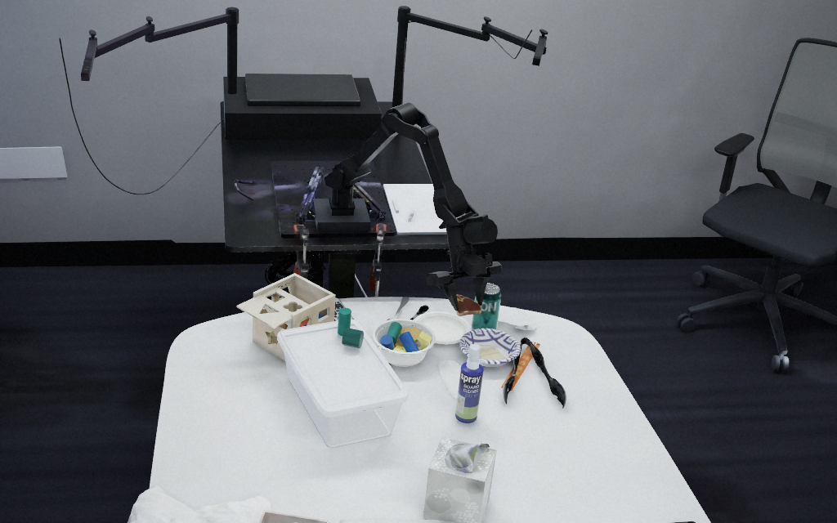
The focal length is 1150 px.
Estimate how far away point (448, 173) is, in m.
2.77
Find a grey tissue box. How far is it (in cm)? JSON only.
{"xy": [465, 502], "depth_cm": 225.5}
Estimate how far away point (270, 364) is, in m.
2.73
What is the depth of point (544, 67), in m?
4.42
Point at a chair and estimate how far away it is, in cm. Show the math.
Pixel: (799, 240)
Edges: (759, 309), (818, 39)
Size in pixels = √((818 - 759)² + (309 - 39)²) = 276 px
True size ≈ 105.9 cm
Depth = focal length · true size / size in pixels = 1150 · 105.9 / 276 = 441.2 cm
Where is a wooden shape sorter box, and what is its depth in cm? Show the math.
Pixel: (264, 318)
Edges: (252, 340), (318, 286)
Size in pixels = √((318 - 252)² + (340 - 286)²) = 85 px
True size ≈ 21.0 cm
Depth = focal length · true size / size in pixels = 1150 · 21.0 / 85 = 284.1 cm
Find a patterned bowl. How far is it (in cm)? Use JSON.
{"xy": [483, 334], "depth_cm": 286.7}
